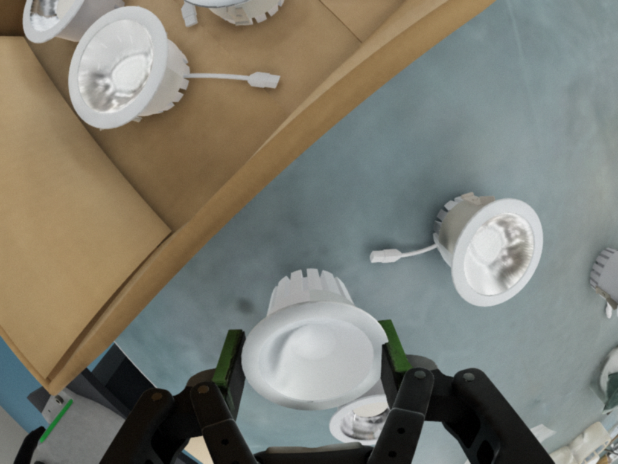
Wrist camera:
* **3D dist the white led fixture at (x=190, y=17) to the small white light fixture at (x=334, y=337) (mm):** 203
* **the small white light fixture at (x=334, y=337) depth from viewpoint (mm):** 140
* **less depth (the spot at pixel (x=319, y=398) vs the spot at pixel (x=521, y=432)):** spot at pixel (x=521, y=432)
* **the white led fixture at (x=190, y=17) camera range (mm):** 144
